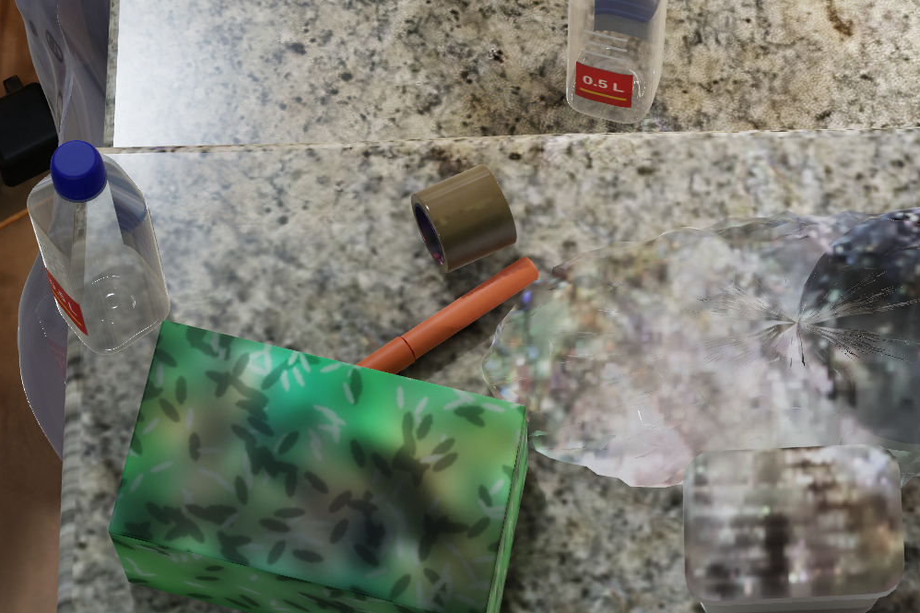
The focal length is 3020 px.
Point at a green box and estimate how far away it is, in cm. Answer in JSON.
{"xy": [206, 503], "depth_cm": 173.3}
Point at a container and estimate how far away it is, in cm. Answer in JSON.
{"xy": [738, 509], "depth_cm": 176.1}
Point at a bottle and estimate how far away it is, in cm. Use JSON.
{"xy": [597, 69], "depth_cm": 203.0}
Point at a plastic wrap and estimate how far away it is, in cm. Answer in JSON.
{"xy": [858, 352], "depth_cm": 182.7}
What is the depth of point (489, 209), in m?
1.864
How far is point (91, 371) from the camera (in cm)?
187.3
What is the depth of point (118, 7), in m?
2.138
